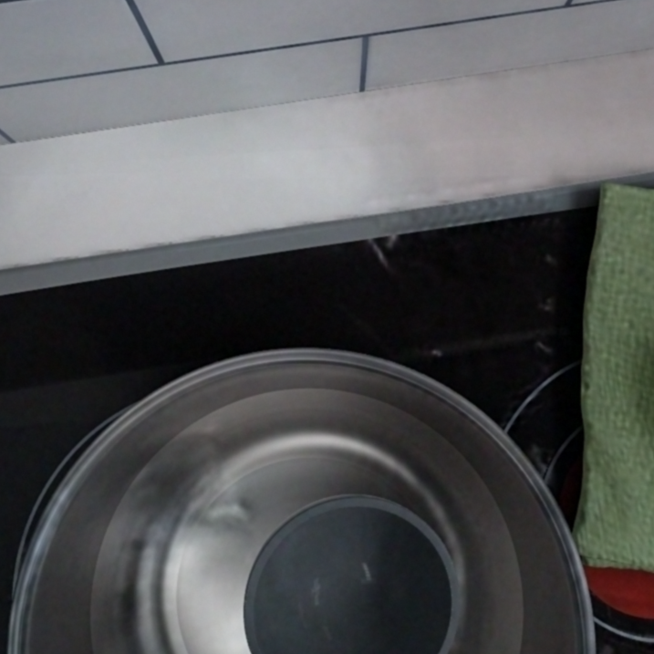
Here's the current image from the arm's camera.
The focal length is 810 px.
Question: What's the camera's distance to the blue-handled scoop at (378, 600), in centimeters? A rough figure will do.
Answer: I'd estimate 15 centimeters.

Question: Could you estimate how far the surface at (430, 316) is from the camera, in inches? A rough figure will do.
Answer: The camera is 9 inches from the surface at (430, 316).

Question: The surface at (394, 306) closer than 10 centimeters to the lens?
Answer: No

